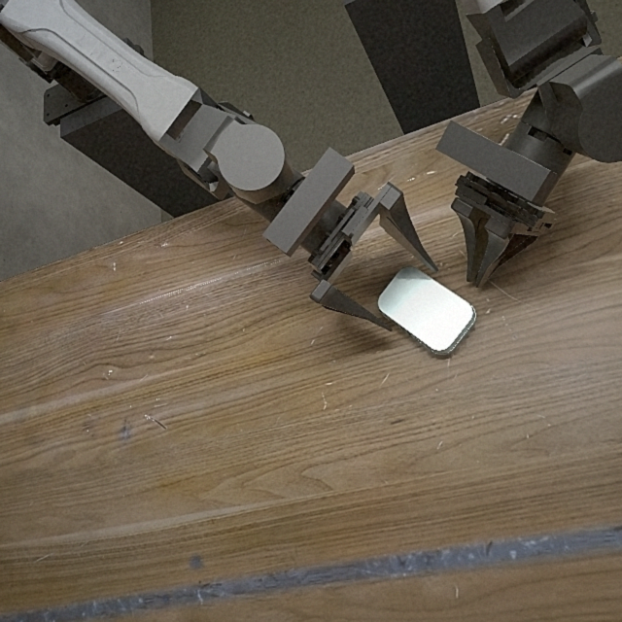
depth reading for the small tin can located at (402, 302) (centimeters): 62.2
depth reading for the surface at (266, 136) (centimeters): 48.9
depth reading for the surface at (86, 28) (centimeters): 54.5
